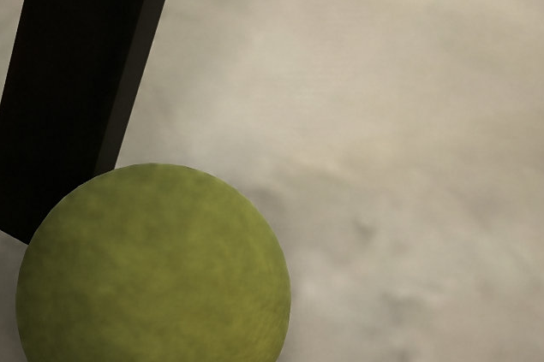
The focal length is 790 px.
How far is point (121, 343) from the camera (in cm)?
15.7
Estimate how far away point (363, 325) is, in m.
0.224
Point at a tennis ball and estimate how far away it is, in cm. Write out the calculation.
Location: (121, 281)
Endpoints: (16, 289), (290, 289)
Size in the image = 290 - 16 = 274 px
Actual size ≈ 6.0 cm
Distance from the camera = focal length * actual size / size in the image = 790 * 6.0 / 274 = 17.3 cm
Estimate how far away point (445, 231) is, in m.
0.243
